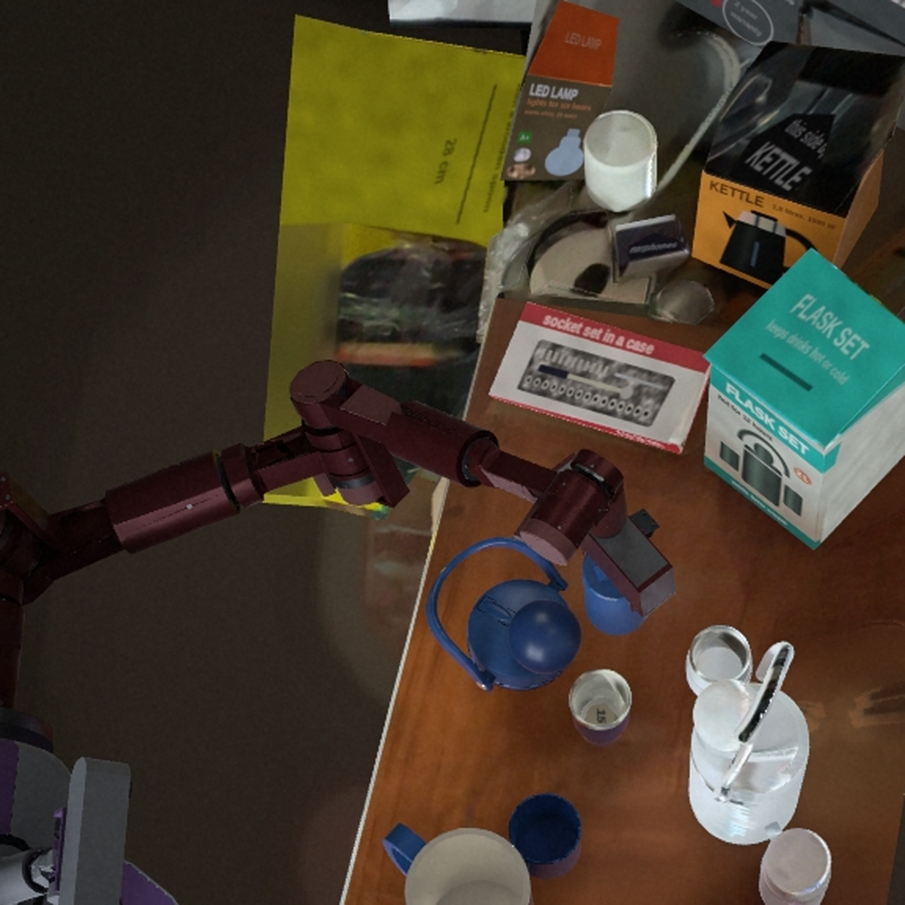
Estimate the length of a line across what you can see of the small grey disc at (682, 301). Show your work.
Physical span ≈ 8.1 cm
Opposite edges: (649, 298), (714, 304)
Span in pixels = √((714 − 649)² + (304 − 298)²) = 65 px
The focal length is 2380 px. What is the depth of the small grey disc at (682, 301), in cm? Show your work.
Distance = focal length × physical span ÷ span in pixels = 2380 × 8.1 ÷ 65 = 296.6 cm
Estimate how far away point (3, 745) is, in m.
2.262
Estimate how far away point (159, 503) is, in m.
2.466
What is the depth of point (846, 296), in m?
2.609
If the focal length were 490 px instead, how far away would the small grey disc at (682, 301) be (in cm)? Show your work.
Distance = focal length × physical span ÷ span in pixels = 490 × 8.1 ÷ 65 = 61.1 cm
